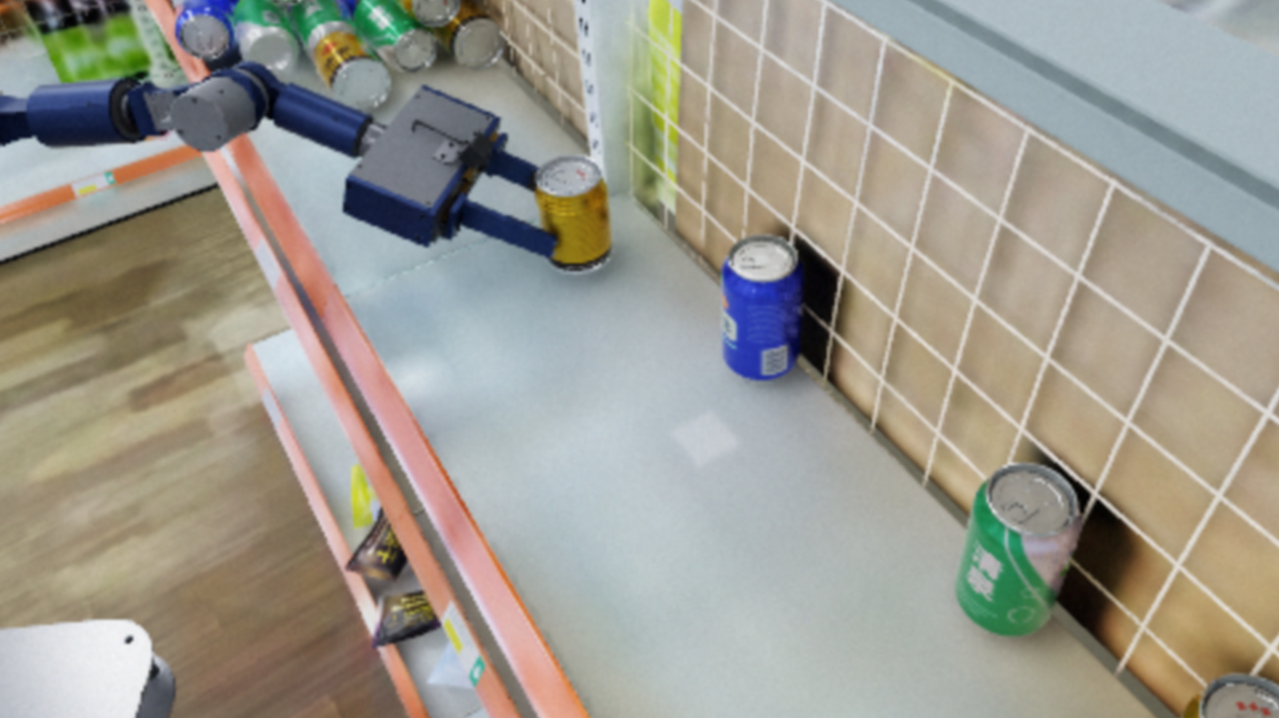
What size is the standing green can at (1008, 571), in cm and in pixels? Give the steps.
Physical size: about 11.8 cm
Opposite edges: (989, 629), (1043, 465)
Apparent size = sqrt((1043 - 989)^2 + (629 - 465)^2) = 173 px
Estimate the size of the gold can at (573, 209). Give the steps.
Physical size: about 10.9 cm
Opposite edges: (567, 154), (580, 273)
Apparent size = sqrt((580 - 567)^2 + (273 - 154)^2) = 120 px
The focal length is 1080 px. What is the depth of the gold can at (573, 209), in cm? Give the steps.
Distance = focal length * physical size / apparent size = 1080 * 10.9 / 120 = 98.1 cm
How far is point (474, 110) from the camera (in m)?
1.035
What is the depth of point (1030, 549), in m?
0.656
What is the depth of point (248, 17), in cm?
129.5
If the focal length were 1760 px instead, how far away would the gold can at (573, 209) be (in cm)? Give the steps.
Distance = focal length * physical size / apparent size = 1760 * 10.9 / 120 = 159.9 cm
